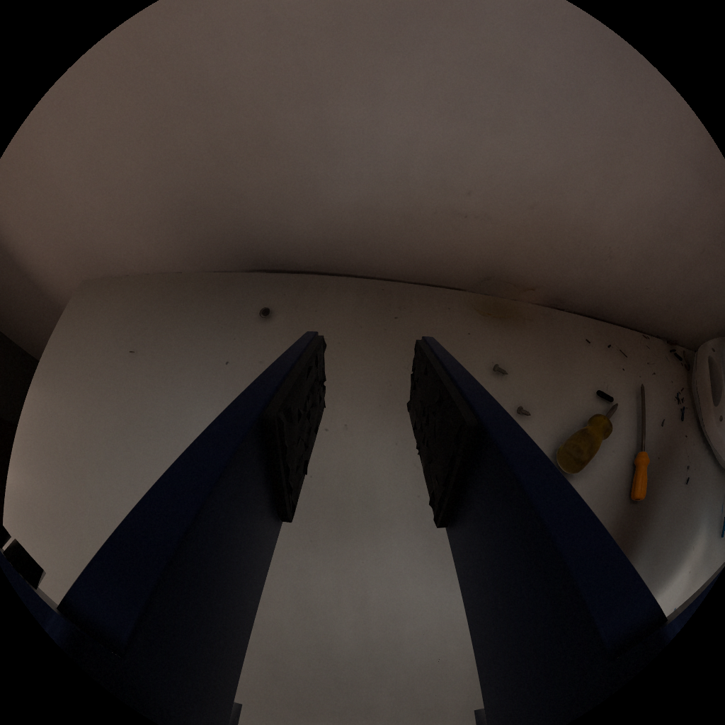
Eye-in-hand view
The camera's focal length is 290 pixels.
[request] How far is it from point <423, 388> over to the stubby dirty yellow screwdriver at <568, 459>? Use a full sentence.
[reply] The straight-line distance between point <423, 388> and the stubby dirty yellow screwdriver at <568, 459> is 0.188 meters.
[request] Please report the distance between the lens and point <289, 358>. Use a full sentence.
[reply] The scene depth at point <289, 358> is 0.063 meters.
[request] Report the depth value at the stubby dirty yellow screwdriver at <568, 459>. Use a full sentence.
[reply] In camera coordinates, the stubby dirty yellow screwdriver at <568, 459> has a depth of 0.172 meters.
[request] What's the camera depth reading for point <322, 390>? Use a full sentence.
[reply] In this image, the depth of point <322, 390> is roughly 0.089 meters.
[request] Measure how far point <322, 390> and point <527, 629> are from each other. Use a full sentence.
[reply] The 3D distance between point <322, 390> and point <527, 629> comes to 0.080 meters.
